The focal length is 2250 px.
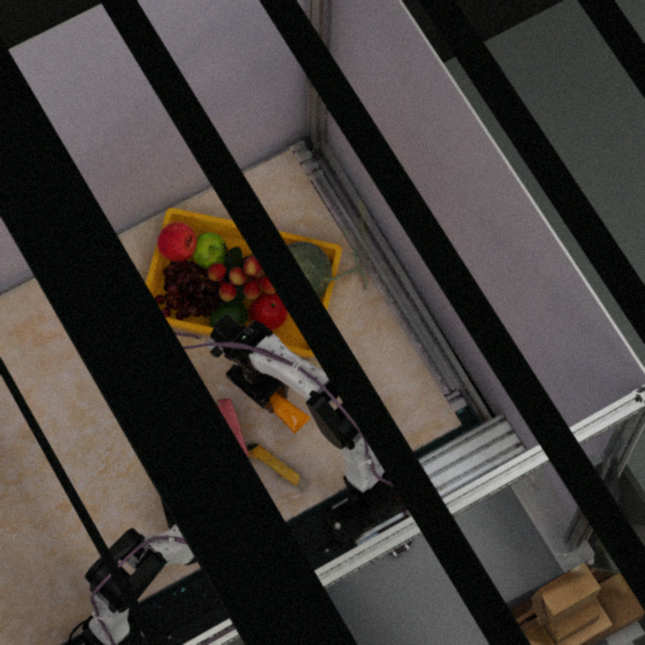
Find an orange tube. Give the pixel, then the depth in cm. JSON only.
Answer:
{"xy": [291, 415], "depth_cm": 447.1}

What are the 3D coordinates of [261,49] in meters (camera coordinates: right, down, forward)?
(-0.117, -0.526, 4.337)

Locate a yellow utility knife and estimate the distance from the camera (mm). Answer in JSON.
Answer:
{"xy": [272, 461], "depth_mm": 4526}

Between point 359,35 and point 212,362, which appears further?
point 212,362

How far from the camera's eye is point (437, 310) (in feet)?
15.302

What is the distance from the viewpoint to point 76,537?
4482 millimetres

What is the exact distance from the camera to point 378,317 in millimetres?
4649

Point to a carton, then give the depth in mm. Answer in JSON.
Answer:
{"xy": [577, 582], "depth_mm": 4213}

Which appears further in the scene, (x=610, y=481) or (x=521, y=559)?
(x=521, y=559)

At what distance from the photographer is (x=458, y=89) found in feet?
12.484

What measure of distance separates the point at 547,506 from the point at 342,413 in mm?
587

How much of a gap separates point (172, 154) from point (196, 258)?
0.231 metres

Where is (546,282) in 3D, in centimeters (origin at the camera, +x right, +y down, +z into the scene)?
(38.6, -6.9, 388.0)

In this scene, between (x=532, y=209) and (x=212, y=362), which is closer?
(x=532, y=209)

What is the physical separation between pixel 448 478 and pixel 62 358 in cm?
82.8

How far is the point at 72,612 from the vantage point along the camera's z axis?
4430 millimetres

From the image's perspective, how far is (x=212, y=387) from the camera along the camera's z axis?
180.81 inches

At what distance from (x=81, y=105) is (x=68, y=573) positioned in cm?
95.4

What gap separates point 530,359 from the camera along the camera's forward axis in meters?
4.210

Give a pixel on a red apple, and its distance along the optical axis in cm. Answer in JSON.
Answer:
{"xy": [179, 239], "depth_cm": 457.4}

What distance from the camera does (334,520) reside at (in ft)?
14.694
